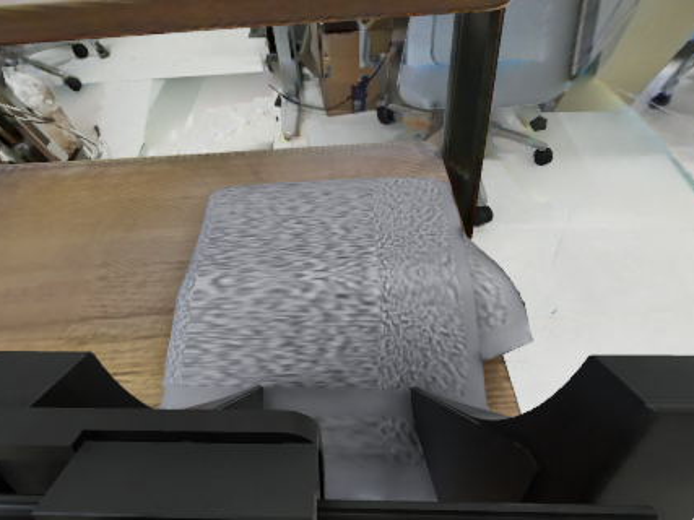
what's the real distance the spot at pixel (226,125) to the spot at pixel (78,337)
I need it in metres. Number only. 1.427
Can you see whether the spot at pixel (460,272) or the spot at pixel (312,213) is farther from the camera? spot at pixel (312,213)
how far is it the spot at pixel (312,213) to the spot at pixel (17,294)
I need it in metres. Number only. 0.213
Depth to the spot at pixel (294,197), please. I need it in metres. Number only. 0.212
